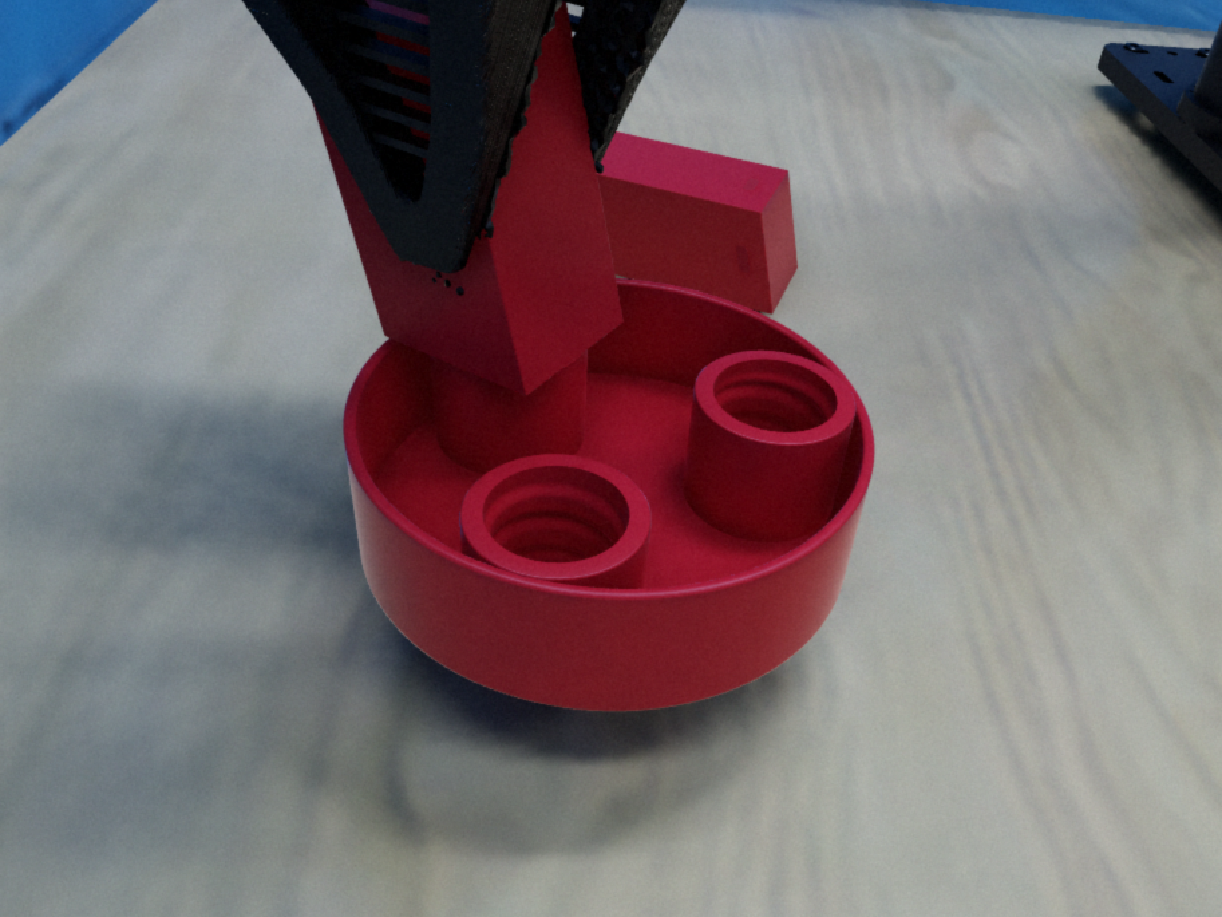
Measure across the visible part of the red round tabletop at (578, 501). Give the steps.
Real span ≈ 9.8 cm
Edges: (357, 534), (873, 459)
Span in pixels = √((873 − 357)² + (534 − 459)²) = 521 px
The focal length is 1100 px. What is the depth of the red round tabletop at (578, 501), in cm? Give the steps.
Distance = focal length × real span / span in pixels = 1100 × 9.8 / 521 = 20.7 cm
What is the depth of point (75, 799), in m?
0.207
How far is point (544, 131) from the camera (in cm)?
20.0
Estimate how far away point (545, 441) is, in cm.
23.0
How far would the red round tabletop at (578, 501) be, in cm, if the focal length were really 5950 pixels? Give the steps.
Distance = focal length × real span / span in pixels = 5950 × 9.8 / 521 = 111.9 cm
